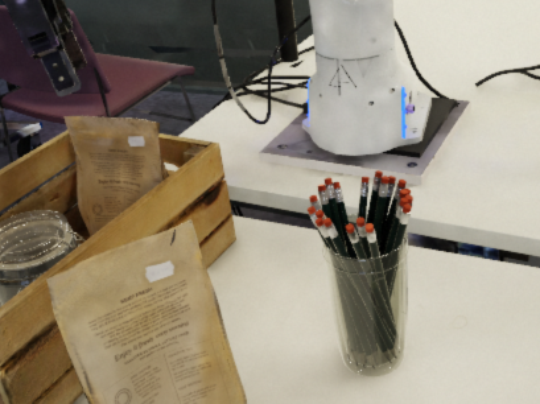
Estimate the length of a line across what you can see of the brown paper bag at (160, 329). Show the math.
Actual size ~ 12.7 cm
Opposite edges: (70, 360), (220, 310)
Size in the image = sqrt((220 - 70)**2 + (360 - 310)**2) = 158 px
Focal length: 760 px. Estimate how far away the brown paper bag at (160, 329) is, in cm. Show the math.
Depth = focal length * actual size / size in the image = 760 * 12.7 / 158 = 61.1 cm
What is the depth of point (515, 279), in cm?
83.7
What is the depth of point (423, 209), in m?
0.956
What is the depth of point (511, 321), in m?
0.776
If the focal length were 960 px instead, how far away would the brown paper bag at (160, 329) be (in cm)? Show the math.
Depth = focal length * actual size / size in the image = 960 * 12.7 / 158 = 77.2 cm
